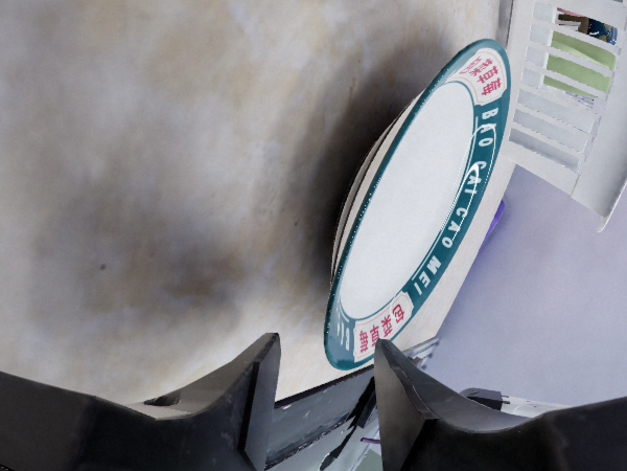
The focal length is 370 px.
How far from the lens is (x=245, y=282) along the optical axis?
14.5 cm

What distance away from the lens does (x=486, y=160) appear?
25.1 centimetres

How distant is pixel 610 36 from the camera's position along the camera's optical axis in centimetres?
34.3

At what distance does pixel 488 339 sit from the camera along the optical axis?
702 millimetres

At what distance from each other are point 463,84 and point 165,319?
18.0 centimetres

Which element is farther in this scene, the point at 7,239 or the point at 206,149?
the point at 206,149

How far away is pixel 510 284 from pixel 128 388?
0.76m

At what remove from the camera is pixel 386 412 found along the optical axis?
4.38 inches

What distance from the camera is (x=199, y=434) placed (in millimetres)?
63

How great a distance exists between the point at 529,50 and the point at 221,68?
33.1 cm

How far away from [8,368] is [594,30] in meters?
0.61

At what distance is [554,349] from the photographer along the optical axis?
2.047 ft

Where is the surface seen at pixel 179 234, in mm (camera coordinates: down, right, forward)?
(0, -41, 109)

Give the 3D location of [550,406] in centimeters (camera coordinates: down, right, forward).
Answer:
(21.4, 29.8, 36.6)

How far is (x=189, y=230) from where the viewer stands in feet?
0.37

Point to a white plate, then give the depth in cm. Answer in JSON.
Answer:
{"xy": [398, 239], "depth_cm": 21.5}

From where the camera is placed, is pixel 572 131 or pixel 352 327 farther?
pixel 572 131

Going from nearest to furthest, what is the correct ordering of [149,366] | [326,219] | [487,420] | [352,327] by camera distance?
[487,420], [149,366], [326,219], [352,327]
